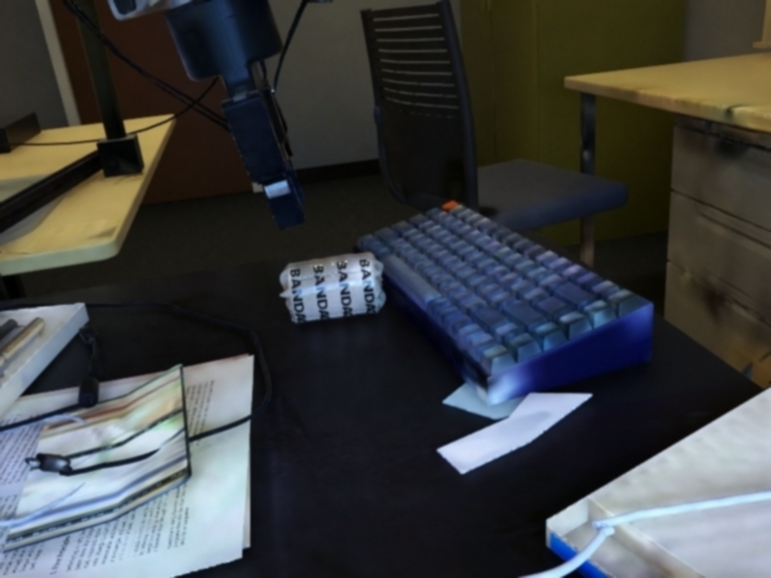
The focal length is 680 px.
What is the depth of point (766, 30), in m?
1.897
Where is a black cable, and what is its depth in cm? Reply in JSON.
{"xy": [267, 400], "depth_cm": 45.5}
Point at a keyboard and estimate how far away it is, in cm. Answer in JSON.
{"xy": [489, 327], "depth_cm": 46.5}
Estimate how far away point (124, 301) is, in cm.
67.9
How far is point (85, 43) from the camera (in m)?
1.085
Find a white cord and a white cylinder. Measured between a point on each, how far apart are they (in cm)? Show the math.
White cord: pixel (602, 531), depth ≈ 28.8 cm
White cylinder: pixel (365, 295), depth ≈ 56.5 cm
Gap across the image ≈ 14.5 cm
Depth gap = 56.5 − 28.8 = 27.7 cm
Straight-line distance = √(gap across the image² + depth gap²) = √(14.5² + 27.7²) = 31.3 cm
